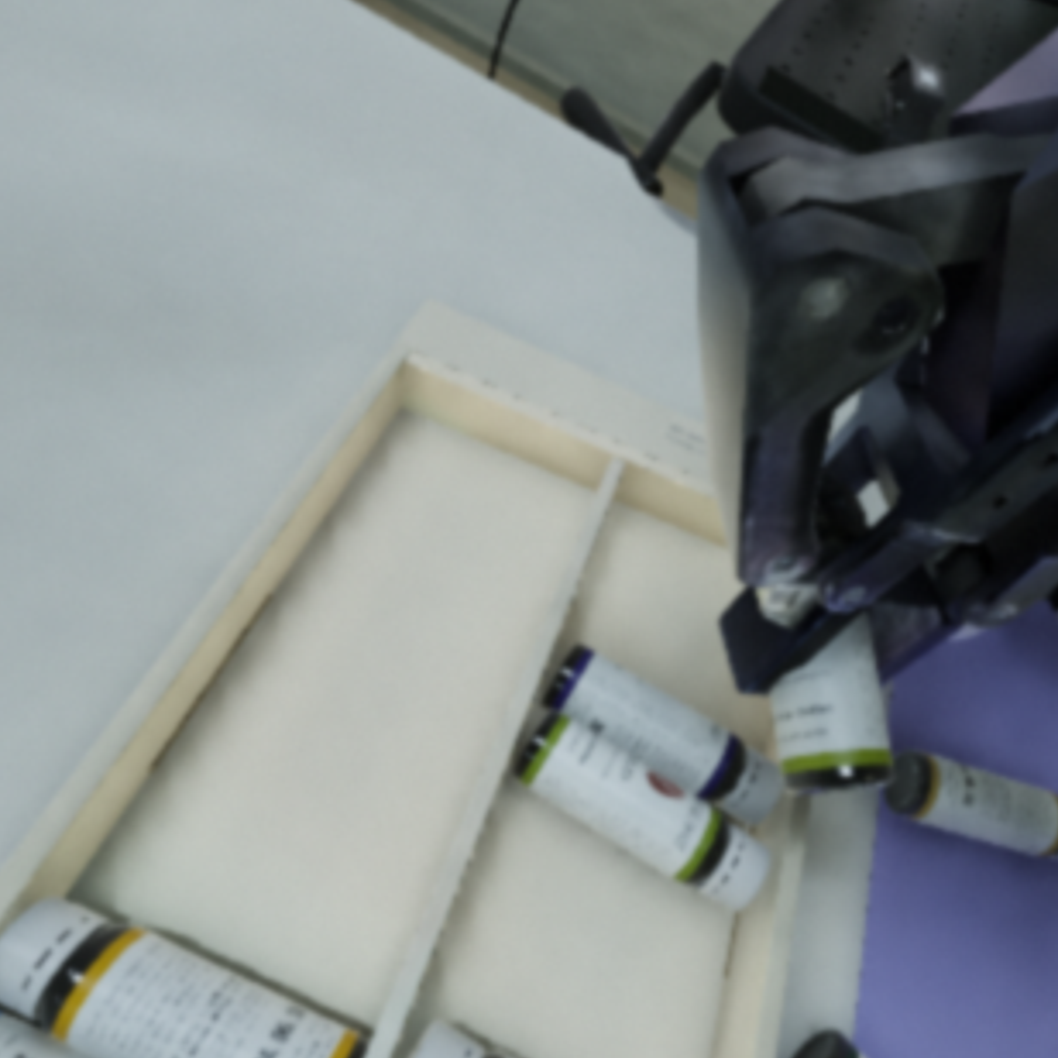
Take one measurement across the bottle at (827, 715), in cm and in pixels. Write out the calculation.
True size ~ 2.8 cm
Edge pixels: (817, 653), (840, 789)
Size in pixels = sqrt((840 - 817)**2 + (789 - 653)**2) = 138 px
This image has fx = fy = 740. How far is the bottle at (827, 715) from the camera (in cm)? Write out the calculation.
Depth = focal length * true size / size in pixels = 740 * 2.8 / 138 = 15.0 cm
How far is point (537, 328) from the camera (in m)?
0.333
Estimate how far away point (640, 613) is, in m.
0.273
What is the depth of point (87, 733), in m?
0.198
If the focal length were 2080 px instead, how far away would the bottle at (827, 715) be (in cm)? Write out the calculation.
Depth = focal length * true size / size in pixels = 2080 * 2.8 / 138 = 42.2 cm
